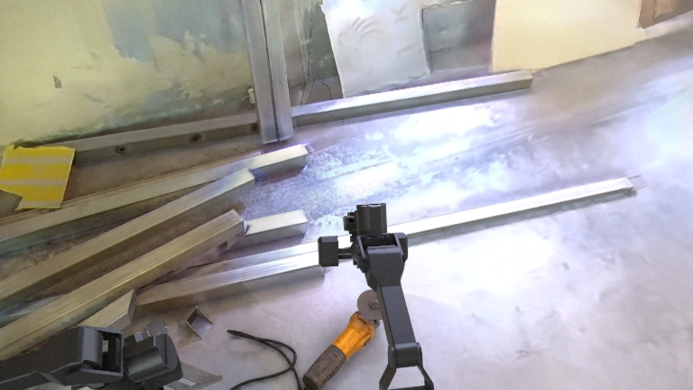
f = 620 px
Find the distance between the steel tube @ [17, 292] and the camera. I need it in feet.
Answer:
4.7
Is it the case that the long silver metal stud @ [433, 225] is closer to the camera than the spot at pixel [183, 282]?
Answer:
No.
Say which is more distant from the camera: the spot at pixel [15, 95] or the spot at pixel [444, 143].
Answer:
spot at pixel [444, 143]
From the camera's viewpoint, is the spot at pixel [592, 159] closer in than the spot at pixel [304, 247]?
Answer:
No.
